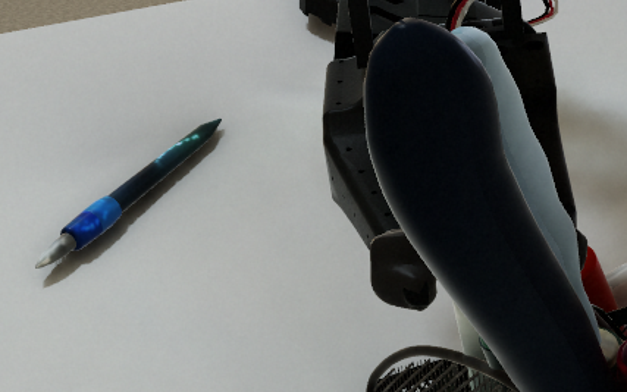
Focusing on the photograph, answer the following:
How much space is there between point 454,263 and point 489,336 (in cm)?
2.3

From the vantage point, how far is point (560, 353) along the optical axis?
199 mm

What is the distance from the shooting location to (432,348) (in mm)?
278

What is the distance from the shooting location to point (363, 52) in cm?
31.2

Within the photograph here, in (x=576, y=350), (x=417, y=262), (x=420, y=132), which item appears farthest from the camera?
(x=417, y=262)

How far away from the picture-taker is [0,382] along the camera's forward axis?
38.6cm

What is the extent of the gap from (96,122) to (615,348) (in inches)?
13.53

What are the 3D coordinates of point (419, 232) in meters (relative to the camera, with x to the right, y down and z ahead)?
(0.017, 0.006, 0.172)

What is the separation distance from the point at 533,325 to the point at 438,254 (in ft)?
0.09

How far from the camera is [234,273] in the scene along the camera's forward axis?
43.6 centimetres

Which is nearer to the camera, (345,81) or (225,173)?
(345,81)

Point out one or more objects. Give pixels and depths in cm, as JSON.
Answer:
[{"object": "pen", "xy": [80, 234], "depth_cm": 43.6}]

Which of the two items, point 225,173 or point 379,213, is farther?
point 225,173

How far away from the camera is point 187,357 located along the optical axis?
399mm

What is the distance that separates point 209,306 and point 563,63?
0.26 m

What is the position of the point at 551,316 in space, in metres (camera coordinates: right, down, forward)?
(0.043, 0.022, 0.194)

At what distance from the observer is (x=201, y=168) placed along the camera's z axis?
0.49m

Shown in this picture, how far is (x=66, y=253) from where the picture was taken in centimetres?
43.4
